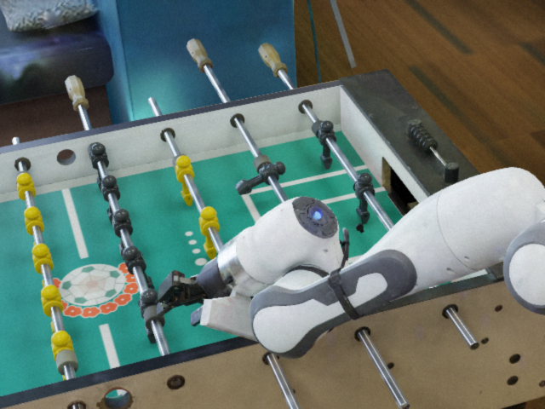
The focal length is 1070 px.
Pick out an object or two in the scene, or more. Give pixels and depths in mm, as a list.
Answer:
- foosball rod (210, 225): 1896 mm

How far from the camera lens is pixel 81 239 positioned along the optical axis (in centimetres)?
202.9

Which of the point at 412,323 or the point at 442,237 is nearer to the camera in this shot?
the point at 442,237

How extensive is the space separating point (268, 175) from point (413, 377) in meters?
0.499

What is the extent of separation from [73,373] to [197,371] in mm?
190

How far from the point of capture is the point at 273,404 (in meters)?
1.684

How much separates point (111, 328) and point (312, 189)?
53.1 cm

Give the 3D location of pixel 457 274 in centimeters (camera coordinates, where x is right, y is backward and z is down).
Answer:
(22.7, -130.5, 8.6)

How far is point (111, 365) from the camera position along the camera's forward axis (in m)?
1.741

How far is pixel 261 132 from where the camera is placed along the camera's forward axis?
2.252 metres

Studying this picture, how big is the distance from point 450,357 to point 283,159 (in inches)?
25.34

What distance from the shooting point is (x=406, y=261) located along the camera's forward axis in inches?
50.84

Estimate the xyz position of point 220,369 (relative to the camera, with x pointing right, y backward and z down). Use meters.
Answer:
(-0.079, -1.608, 0.249)

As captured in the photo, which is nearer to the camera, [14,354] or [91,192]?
[14,354]

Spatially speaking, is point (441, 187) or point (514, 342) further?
point (441, 187)

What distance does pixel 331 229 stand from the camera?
4.708 ft

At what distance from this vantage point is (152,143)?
2.185 m

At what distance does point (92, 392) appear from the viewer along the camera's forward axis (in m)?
1.555
